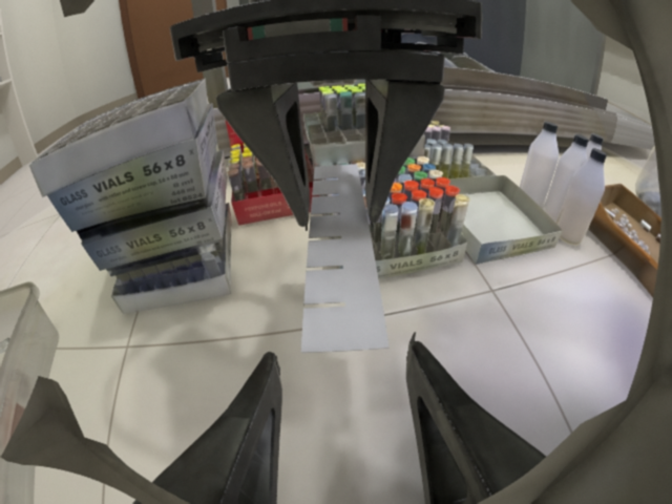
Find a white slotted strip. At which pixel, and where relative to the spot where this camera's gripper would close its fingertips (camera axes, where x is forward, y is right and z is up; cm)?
(353,246), offset (3.1, 0.5, 4.1)

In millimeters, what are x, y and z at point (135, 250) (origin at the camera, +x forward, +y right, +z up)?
(238, -190, 1)

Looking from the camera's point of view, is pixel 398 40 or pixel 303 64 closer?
pixel 303 64

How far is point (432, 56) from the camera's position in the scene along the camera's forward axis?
73mm

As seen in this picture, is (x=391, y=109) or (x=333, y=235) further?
(x=333, y=235)

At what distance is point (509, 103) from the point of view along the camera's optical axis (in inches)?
19.44

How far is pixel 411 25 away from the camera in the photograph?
72 mm

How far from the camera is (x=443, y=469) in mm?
74

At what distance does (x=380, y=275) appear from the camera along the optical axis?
0.313m

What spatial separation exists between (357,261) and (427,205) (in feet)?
0.584

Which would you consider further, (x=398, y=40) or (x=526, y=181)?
(x=526, y=181)

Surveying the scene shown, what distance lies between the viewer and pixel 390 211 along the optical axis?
0.889 feet

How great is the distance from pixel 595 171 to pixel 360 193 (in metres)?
0.347

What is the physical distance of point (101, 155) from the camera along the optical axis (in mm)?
162

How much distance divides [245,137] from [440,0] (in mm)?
79

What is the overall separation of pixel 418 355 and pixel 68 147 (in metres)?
0.253

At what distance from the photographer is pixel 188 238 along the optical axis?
251 millimetres

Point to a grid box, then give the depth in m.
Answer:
(161, 122), 0.167 m

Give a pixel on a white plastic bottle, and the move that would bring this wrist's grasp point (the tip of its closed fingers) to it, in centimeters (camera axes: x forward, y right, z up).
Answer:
(542, 152), offset (25.2, 30.6, 18.7)

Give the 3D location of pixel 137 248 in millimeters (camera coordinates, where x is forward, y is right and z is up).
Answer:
(237, -187, 3)
